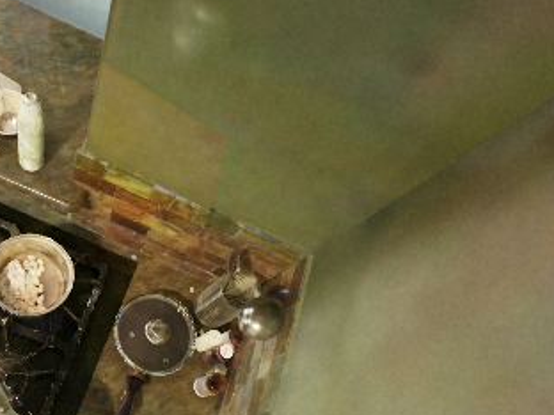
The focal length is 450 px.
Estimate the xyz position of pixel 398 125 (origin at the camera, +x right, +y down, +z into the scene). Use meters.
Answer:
(0.138, -0.098, 0.706)

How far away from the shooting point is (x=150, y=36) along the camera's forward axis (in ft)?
2.074

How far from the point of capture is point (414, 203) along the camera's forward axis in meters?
0.775

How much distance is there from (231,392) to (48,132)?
72.4cm

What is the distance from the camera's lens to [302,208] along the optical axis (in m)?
0.882

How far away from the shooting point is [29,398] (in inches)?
31.95

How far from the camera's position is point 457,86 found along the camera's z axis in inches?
25.60

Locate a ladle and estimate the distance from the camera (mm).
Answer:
(269, 313), 864 mm

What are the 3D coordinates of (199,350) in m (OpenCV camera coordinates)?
(-0.194, 0.352, 1.054)

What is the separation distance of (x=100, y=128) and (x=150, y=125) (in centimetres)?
10.4

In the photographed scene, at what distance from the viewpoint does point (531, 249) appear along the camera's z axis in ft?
1.808

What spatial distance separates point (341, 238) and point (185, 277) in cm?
42.4

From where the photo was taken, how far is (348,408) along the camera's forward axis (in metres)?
0.641

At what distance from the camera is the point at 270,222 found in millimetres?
934
